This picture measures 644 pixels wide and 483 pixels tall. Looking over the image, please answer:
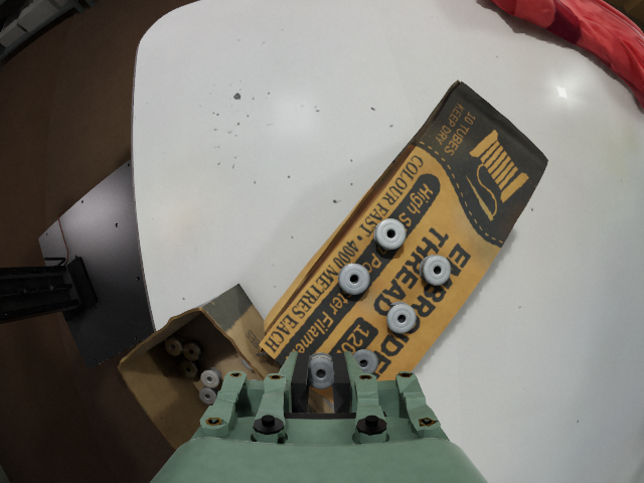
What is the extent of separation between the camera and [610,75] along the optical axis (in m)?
0.337

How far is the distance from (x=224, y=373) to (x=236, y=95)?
32.2 cm

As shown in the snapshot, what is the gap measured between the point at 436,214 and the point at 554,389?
0.351 metres

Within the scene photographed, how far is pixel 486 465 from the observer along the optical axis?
0.311m

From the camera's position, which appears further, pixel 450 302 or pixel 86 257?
pixel 86 257

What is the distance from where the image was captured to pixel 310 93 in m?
0.328

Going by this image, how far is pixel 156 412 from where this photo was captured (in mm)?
228

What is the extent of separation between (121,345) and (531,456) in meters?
1.089

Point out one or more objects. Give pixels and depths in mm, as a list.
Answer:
- gray bobbin (394,230): 211 mm

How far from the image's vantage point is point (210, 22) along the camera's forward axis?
33.2 cm

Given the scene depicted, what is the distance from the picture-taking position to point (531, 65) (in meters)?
0.333

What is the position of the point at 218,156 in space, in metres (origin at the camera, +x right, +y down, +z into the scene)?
(-0.116, -0.096, 0.325)

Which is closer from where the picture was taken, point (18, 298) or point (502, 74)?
point (502, 74)

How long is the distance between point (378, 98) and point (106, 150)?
1445 millimetres

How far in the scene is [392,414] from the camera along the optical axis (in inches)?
5.07

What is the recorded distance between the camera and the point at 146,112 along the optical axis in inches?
12.86

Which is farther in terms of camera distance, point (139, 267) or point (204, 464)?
point (139, 267)

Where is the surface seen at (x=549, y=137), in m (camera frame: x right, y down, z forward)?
(0.317, -0.145, 0.329)
